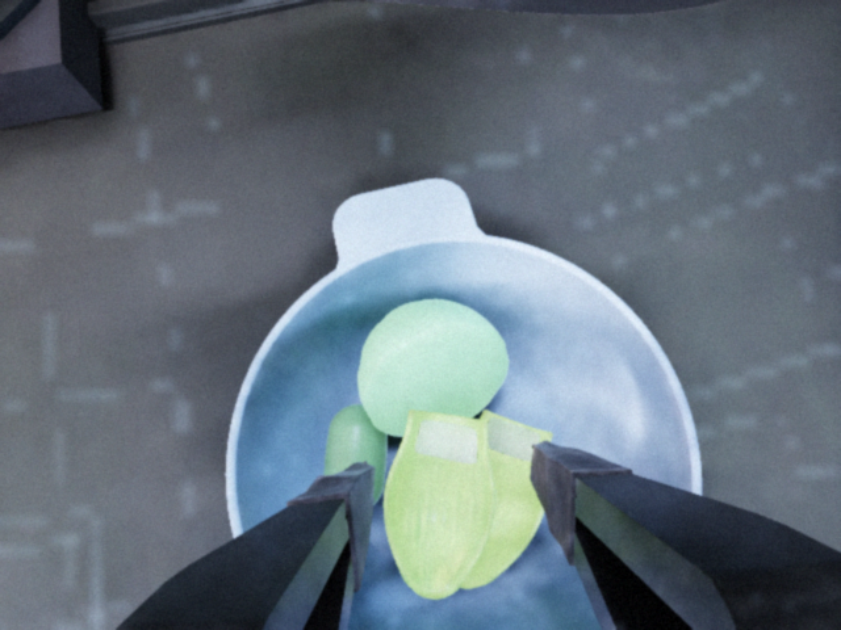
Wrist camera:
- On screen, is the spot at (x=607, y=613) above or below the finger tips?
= below
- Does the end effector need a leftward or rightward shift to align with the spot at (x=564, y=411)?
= right
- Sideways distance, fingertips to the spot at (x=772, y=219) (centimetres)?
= 12.9 to the right
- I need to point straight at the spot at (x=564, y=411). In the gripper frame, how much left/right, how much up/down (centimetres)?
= 4.1 to the right, 1.1 down
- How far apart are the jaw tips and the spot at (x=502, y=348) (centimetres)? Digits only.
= 3.9
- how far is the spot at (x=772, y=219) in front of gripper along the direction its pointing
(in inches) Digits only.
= 3.5
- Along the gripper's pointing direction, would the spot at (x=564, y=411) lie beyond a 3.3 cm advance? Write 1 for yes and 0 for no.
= 1
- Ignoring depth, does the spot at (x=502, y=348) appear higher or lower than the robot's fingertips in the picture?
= higher
